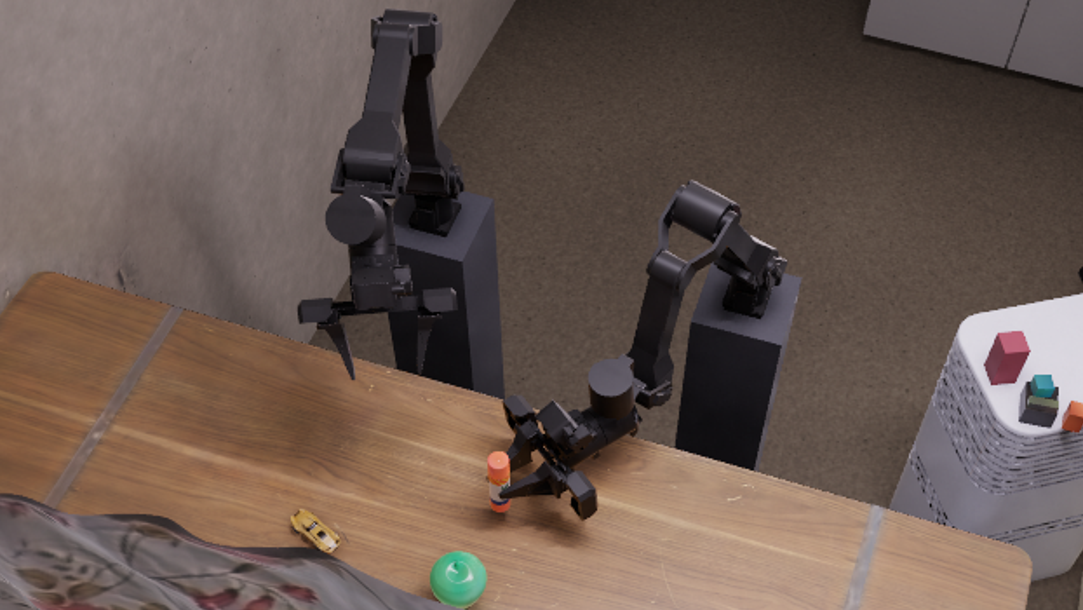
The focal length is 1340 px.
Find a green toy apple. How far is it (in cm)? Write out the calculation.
Position in the image: (462, 572)
Edges: (432, 571), (485, 586)
Size in the image = √((485 − 432)² + (586 − 571)²) = 55 px
True size ≈ 6.8 cm
Depth = focal length × true size / size in the image = 1340 × 6.8 / 55 = 165.7 cm
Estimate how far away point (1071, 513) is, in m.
2.566
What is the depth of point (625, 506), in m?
1.806
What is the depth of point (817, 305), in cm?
317.2
